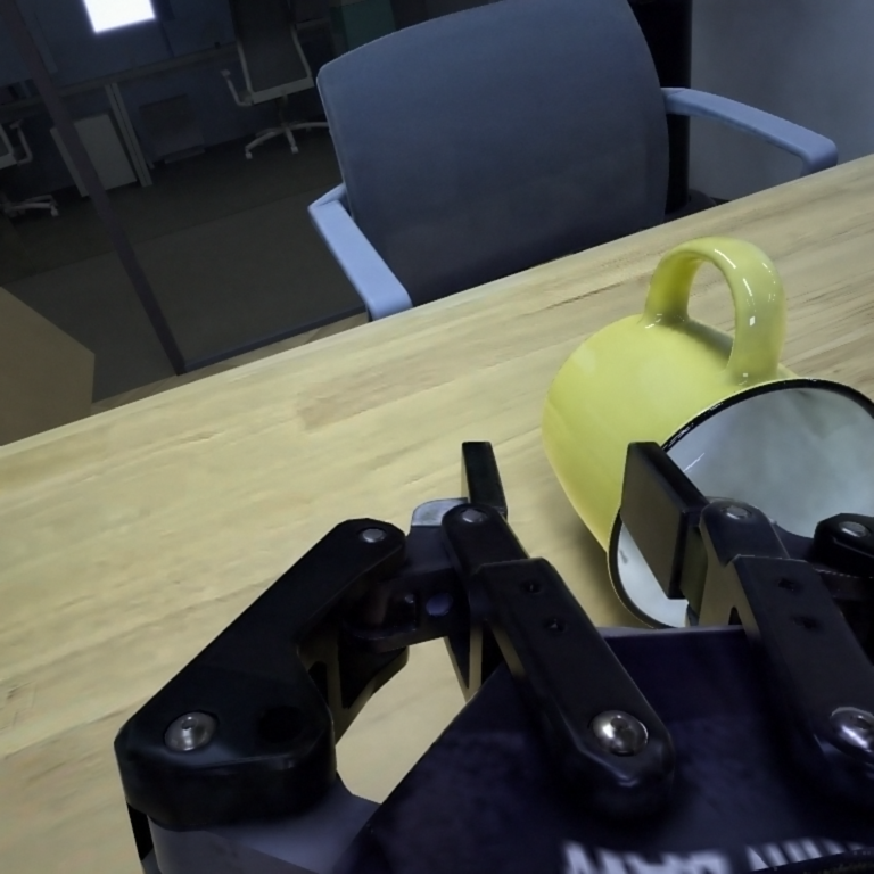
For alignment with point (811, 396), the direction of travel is right.
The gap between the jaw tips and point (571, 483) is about 2.9 in.
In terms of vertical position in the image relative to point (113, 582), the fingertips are further up.
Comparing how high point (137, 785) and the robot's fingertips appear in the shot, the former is lower.
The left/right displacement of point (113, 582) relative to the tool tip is 7.2 in to the left.
